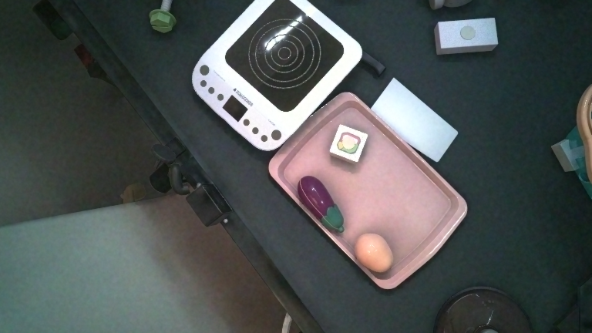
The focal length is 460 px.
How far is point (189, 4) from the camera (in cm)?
62.8
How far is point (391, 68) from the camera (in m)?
0.602
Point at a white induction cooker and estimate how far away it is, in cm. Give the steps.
Pixel: (249, 66)
Edges: (224, 120), (322, 13)
Span in pixels = sqrt((322 - 224)^2 + (120 - 13)^2) = 145 px
Physical span ≈ 18.3 cm
Depth = focal length * physical span / span in pixels = 460 * 18.3 / 145 = 58.1 cm
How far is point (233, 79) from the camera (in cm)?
57.4
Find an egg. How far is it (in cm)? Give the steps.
Pixel: (374, 244)
Edges: (363, 234), (382, 272)
Span in pixels = sqrt((382 - 363)^2 + (272 - 234)^2) = 42 px
Physical span ≈ 4.8 cm
Depth = focal length * physical span / span in pixels = 460 * 4.8 / 42 = 52.6 cm
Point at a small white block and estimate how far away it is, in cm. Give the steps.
Pixel: (344, 146)
Edges: (342, 159), (353, 129)
Span in pixels = sqrt((353 - 342)^2 + (159 - 129)^2) = 32 px
Physical span ≈ 3.9 cm
Depth = focal length * physical span / span in pixels = 460 * 3.9 / 32 = 56.1 cm
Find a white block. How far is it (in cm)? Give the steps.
Pixel: (462, 42)
Edges: (464, 20), (467, 52)
Span in pixels = sqrt((467 - 464)^2 + (52 - 20)^2) = 32 px
Physical span ≈ 4.0 cm
Depth = focal length * physical span / span in pixels = 460 * 4.0 / 32 = 57.5 cm
